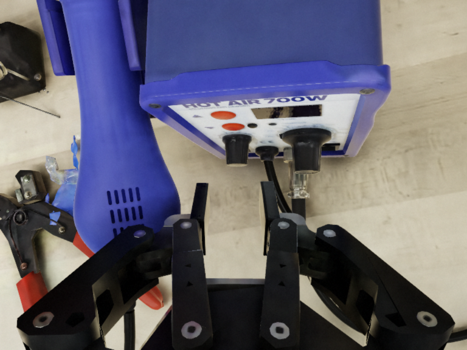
Measured at the fingertips, my distance to the crumpled blue scrap is 6.4 inches.
The hand is nearer to either the spot at (432, 214) or the red-handled pliers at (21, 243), and that one is the spot at (432, 214).
The left/right displacement of the spot at (337, 143) relative to the tool tip is 2.5 inches to the right.
Relative to the end effector, the spot at (399, 129) falls on the right.
To be level with the spot at (337, 143), the gripper must still advance 1.2 inches.
From where the picture was taken, the spot at (399, 129) is about 9.7 inches away.
